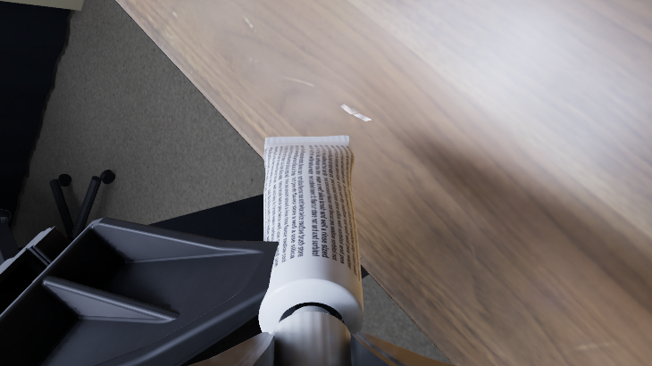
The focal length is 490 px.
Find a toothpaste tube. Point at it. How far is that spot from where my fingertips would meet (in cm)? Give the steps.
Where the fingertips would meet: pixel (308, 349), depth ≈ 10.3 cm
Toothpaste tube: pixel (320, 205), depth ≈ 13.3 cm
Forward = object depth - fingertip depth = 13.3 - 10.3 = 3.0 cm
Right of the fingertips ≈ 0.4 cm
Down from the fingertips ≈ -2.8 cm
Distance = sqrt(forward^2 + right^2 + down^2) = sqrt(3.0^2 + 0.4^2 + (-2.8)^2) = 4.1 cm
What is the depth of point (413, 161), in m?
0.245
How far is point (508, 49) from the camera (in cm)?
21.1
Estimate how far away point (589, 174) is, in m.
0.198
